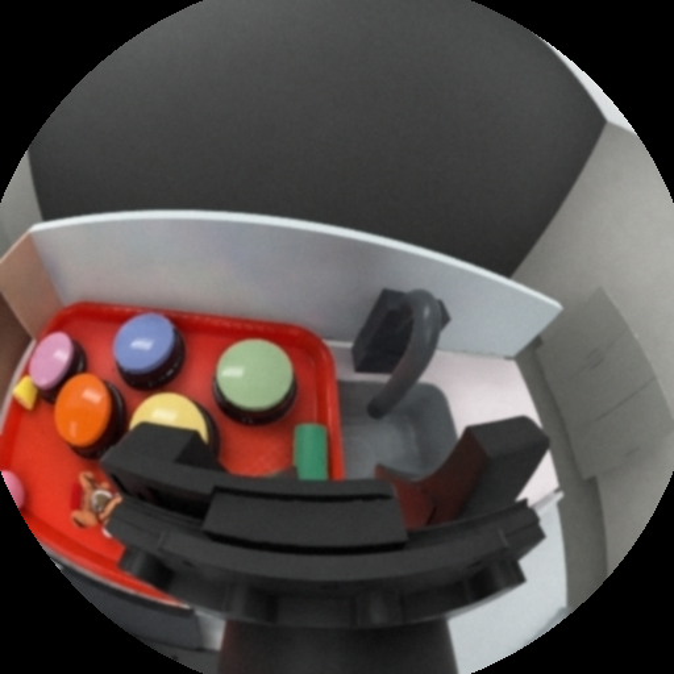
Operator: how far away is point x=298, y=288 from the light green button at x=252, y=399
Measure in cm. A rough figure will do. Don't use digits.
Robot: Thirteen centimetres
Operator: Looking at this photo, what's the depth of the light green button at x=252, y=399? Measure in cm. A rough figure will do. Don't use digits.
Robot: Twenty centimetres
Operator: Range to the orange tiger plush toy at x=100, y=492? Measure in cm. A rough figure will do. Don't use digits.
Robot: Ten centimetres
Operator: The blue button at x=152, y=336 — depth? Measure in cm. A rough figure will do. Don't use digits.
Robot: Twenty centimetres
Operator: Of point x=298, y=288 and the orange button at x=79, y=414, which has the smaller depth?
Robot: The orange button at x=79, y=414
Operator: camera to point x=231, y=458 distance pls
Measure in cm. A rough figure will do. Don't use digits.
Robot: Nineteen centimetres
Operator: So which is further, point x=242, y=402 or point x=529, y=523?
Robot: Point x=242, y=402
